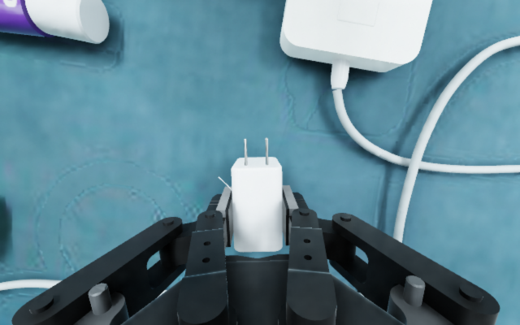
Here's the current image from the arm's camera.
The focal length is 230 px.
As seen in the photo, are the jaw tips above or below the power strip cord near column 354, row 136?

Below.

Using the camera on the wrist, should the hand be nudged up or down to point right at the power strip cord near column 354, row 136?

Up.

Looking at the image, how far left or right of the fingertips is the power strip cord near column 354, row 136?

7.4 cm to the right.

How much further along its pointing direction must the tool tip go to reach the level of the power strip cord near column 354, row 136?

3.5 cm.

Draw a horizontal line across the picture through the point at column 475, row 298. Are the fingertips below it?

No.

